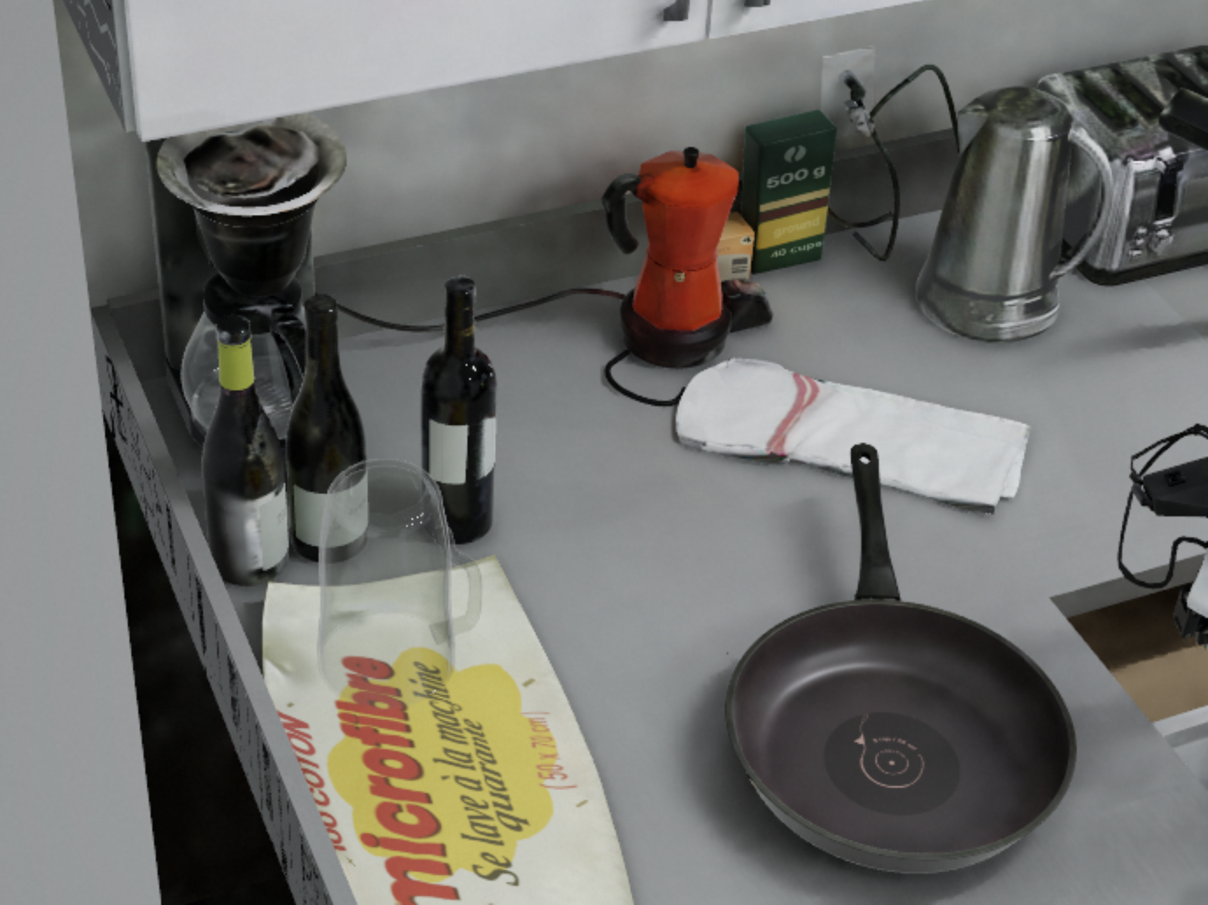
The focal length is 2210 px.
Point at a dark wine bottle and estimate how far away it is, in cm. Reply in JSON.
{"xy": [319, 456], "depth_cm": 211.4}
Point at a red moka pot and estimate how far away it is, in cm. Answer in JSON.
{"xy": [688, 179], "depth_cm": 234.7}
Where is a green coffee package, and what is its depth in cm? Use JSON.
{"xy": [785, 193], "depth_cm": 254.5}
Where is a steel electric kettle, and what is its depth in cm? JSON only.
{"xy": [1002, 153], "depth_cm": 239.4}
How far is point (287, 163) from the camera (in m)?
2.122
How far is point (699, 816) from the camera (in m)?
1.966
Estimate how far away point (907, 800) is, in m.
1.982
